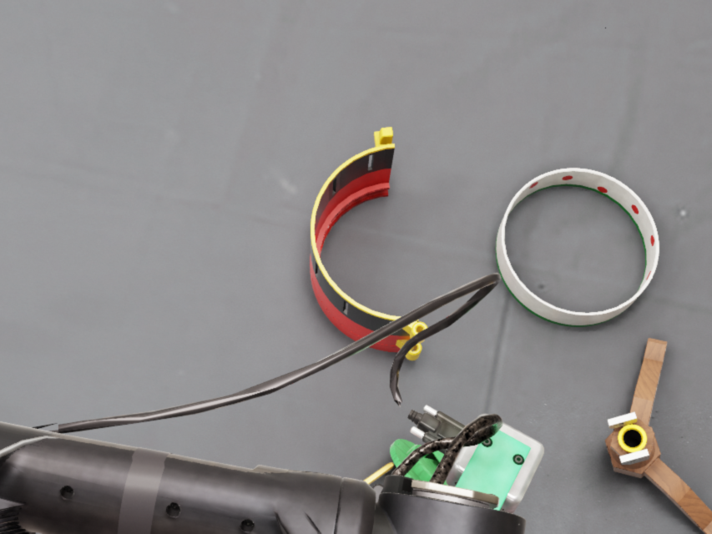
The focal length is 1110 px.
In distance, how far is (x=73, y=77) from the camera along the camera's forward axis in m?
0.97

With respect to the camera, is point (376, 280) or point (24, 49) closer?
point (376, 280)

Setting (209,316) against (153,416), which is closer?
(153,416)

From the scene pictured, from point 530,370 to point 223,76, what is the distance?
0.37 meters

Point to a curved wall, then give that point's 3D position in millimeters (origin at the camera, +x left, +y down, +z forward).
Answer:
(331, 300), at (19, 26, 852)

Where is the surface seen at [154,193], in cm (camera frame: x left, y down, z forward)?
(17.0, -6.2, 93.3)

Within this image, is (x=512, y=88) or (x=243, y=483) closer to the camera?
(x=243, y=483)

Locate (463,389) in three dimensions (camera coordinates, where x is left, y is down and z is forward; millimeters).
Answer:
(-86, 97, 886)

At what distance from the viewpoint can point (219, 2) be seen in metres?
1.00

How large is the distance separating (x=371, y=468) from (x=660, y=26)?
0.48 m

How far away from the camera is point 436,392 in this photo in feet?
2.90

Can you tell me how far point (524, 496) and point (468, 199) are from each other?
0.825ft

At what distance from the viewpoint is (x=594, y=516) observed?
0.86 m

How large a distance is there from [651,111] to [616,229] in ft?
0.39

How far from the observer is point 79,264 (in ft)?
2.98

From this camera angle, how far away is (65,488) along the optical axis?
0.45 meters

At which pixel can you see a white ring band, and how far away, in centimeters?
[598, 183], 93.4 centimeters

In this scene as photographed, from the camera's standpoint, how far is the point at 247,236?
36.34 inches

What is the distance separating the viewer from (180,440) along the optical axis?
863 mm
